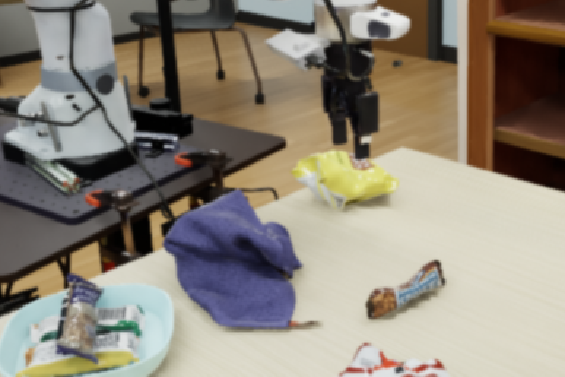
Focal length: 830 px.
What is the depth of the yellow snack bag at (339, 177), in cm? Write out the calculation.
Real span ~ 12.8 cm
Edges: (303, 159), (375, 195)
Apparent span = sqrt((375 - 303)**2 + (195 - 159)**2) = 80 px
Depth = focal length * real span / apparent span = 830 * 12.8 / 80 = 132.8 cm
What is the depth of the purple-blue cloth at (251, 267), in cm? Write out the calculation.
Real span ~ 14.5 cm
Edges: (188, 296), (293, 248)
Apparent span = sqrt((293 - 188)**2 + (296 - 248)**2) = 115 px
Depth = focal length * real span / apparent span = 830 * 14.5 / 115 = 104.7 cm
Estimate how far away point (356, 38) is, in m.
1.138
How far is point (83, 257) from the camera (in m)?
2.693
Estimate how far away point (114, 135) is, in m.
1.356
